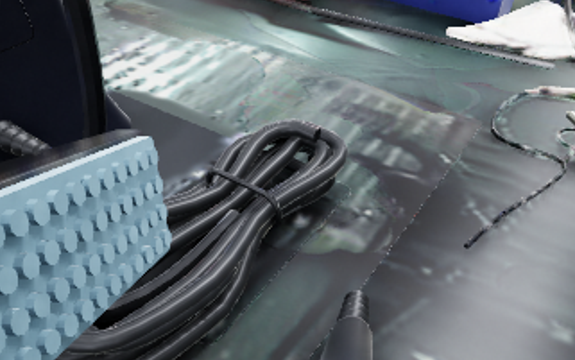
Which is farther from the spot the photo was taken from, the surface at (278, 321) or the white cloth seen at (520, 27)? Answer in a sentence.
Comparing the white cloth seen at (520, 27) and the surface at (278, 321), the more distant object is the white cloth seen at (520, 27).
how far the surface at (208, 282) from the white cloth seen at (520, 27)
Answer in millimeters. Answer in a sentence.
The segment joining the surface at (208, 282) and the white cloth seen at (520, 27) has a length of 271mm.
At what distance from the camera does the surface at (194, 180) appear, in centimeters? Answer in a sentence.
From the viewpoint of this photo, the surface at (194, 180) is 23cm away.
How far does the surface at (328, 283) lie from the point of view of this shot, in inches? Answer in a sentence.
Along the camera's viewing axis, the surface at (328, 283) is 7in out.
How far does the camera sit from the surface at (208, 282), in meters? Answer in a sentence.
The surface at (208, 282) lies at roughly 0.17m from the camera.
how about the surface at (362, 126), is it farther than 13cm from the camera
yes
